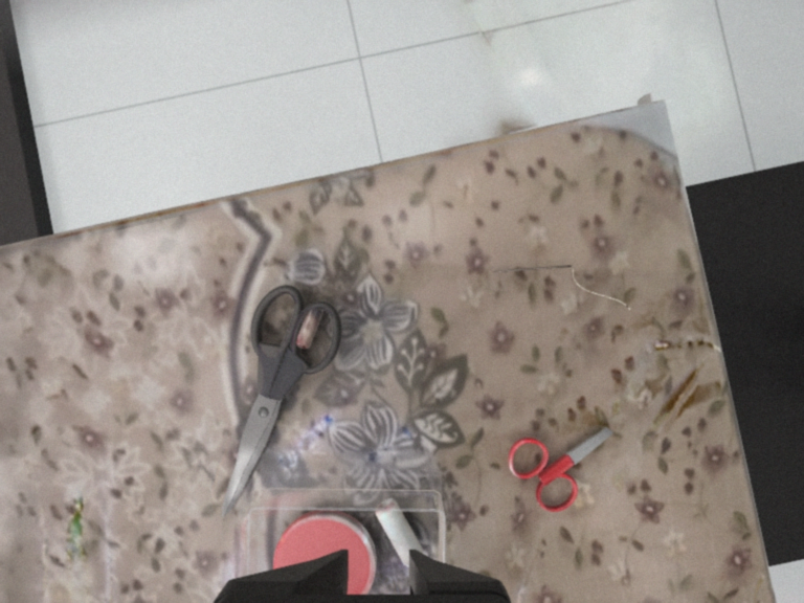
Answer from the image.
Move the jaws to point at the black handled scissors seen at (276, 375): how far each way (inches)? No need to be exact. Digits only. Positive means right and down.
-2, -3

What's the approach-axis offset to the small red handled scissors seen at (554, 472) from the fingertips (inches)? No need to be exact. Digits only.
1

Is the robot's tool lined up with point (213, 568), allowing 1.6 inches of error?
nope

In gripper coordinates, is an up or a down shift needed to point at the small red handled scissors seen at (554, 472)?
up

